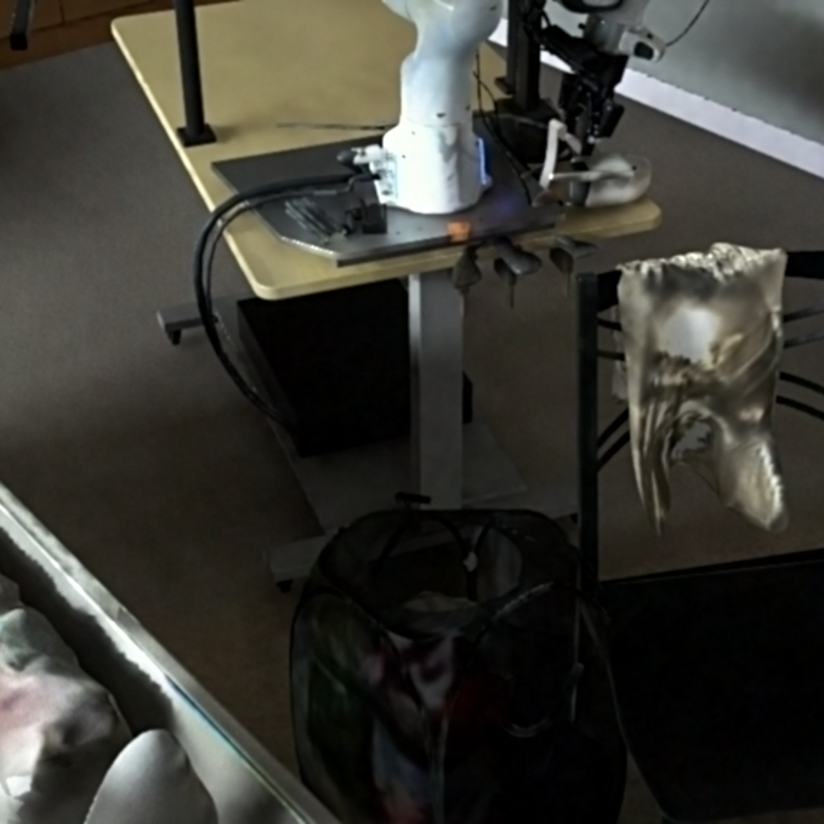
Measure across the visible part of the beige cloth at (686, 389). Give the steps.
Physical size ~ 22.8 cm
Endpoints: (612, 389), (776, 389)
Size in the image = 776 - 612 = 164 px
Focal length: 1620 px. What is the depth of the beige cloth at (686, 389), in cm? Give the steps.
Depth = focal length * physical size / size in the image = 1620 * 22.8 / 164 = 225.2 cm
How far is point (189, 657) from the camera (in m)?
2.863
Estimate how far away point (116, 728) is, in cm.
164.5
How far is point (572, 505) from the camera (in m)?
3.060
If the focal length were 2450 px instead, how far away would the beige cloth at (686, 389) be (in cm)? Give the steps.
Depth = focal length * physical size / size in the image = 2450 * 22.8 / 164 = 340.6 cm
